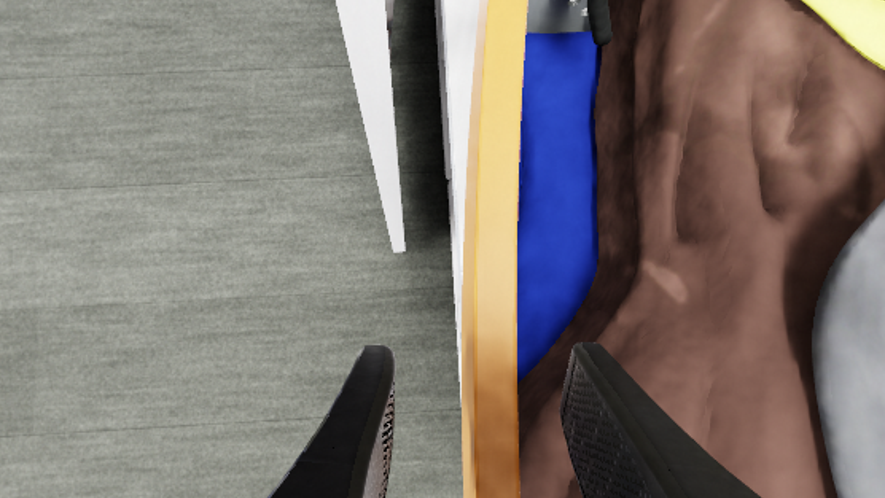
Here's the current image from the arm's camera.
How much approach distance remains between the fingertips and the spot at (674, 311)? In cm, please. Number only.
9.1
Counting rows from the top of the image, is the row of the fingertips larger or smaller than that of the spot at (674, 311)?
Larger.
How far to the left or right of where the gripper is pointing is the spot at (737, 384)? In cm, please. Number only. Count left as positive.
-10.9
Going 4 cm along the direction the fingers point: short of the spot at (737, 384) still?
Yep.
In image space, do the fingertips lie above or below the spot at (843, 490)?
Above.
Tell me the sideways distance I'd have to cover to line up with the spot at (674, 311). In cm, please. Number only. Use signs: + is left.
-9.5
